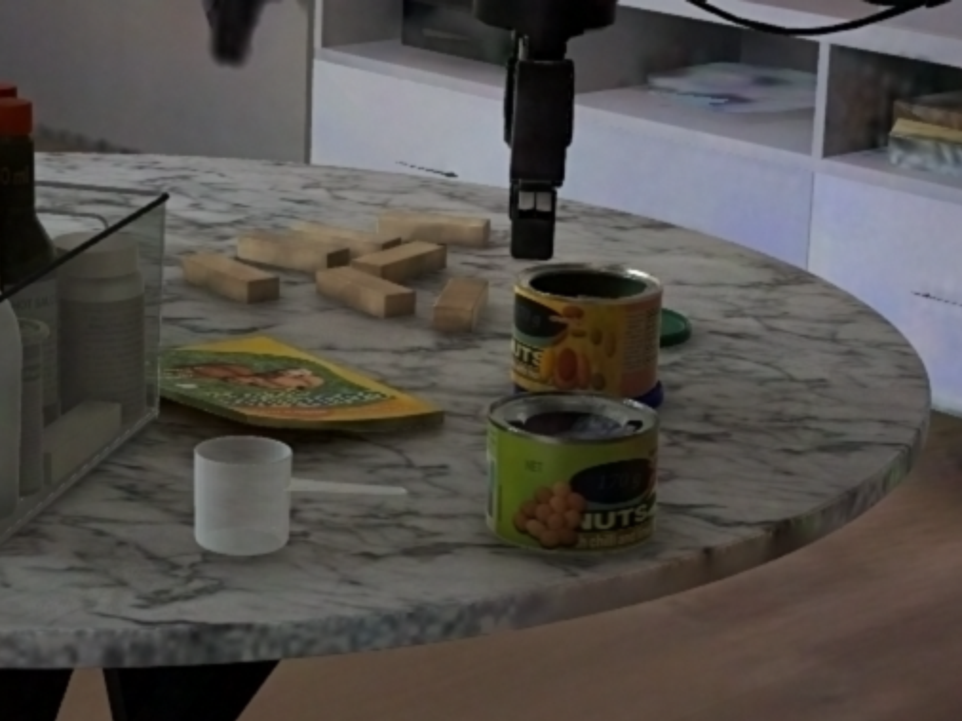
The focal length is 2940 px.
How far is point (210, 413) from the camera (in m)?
1.640
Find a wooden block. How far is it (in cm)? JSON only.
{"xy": [343, 282], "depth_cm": 187.9}
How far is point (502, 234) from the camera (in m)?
2.087
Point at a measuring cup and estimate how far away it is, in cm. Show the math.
Position in the image: (232, 484)
Edge pixels: (193, 495), (404, 495)
Size in the image = 404 − 193 = 211 px
True size ≈ 10.1 cm
Distance = focal length × true size / size in the image = 2940 × 10.1 / 211 = 140.7 cm
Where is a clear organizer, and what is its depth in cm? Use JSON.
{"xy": [48, 347], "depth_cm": 144.4}
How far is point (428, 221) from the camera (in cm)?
204.8
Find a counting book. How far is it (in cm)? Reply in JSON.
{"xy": [280, 375], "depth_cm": 169.0}
